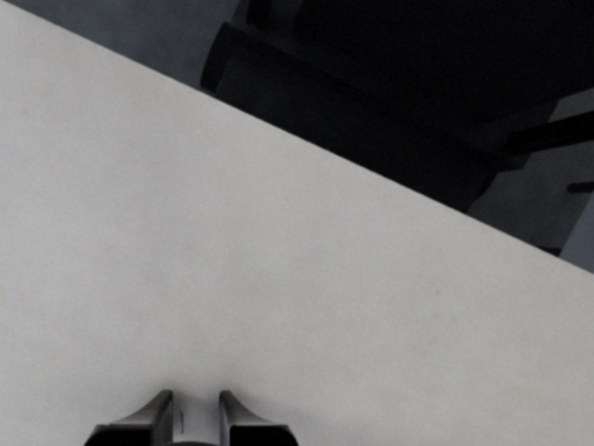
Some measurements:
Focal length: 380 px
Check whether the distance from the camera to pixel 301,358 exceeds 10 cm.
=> yes
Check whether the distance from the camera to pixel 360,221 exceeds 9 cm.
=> yes
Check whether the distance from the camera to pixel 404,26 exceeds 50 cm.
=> yes
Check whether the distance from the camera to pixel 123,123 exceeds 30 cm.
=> no
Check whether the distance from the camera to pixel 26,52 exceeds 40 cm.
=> no
